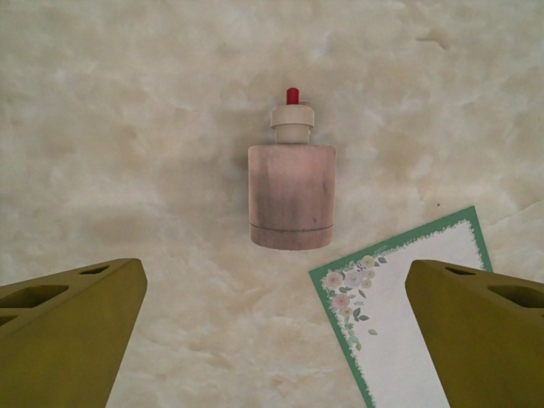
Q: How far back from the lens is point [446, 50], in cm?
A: 20cm.
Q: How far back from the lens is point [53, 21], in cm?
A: 20cm.
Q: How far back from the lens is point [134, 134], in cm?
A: 21cm.
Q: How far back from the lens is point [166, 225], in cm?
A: 23cm.
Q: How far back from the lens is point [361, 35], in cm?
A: 20cm.
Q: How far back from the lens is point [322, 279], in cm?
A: 24cm.
